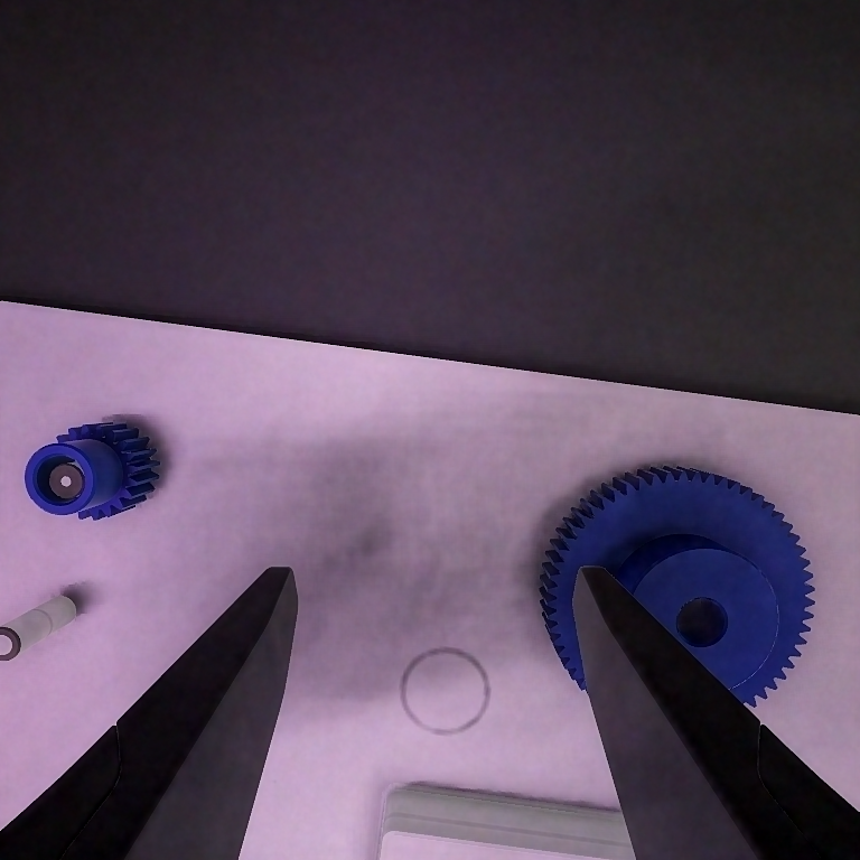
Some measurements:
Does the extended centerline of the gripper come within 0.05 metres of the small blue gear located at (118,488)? No
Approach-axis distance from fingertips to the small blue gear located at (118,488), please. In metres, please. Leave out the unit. 0.029
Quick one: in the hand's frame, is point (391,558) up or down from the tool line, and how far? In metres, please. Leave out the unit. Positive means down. 0.022
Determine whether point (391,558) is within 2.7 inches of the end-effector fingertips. Yes
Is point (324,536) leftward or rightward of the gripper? left
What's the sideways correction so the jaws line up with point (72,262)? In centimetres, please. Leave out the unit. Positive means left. 9.3
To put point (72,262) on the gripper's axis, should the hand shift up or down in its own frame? up
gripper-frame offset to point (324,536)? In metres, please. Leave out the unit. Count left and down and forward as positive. 0.028, 0.017, 0.032
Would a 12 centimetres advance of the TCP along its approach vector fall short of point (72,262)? No
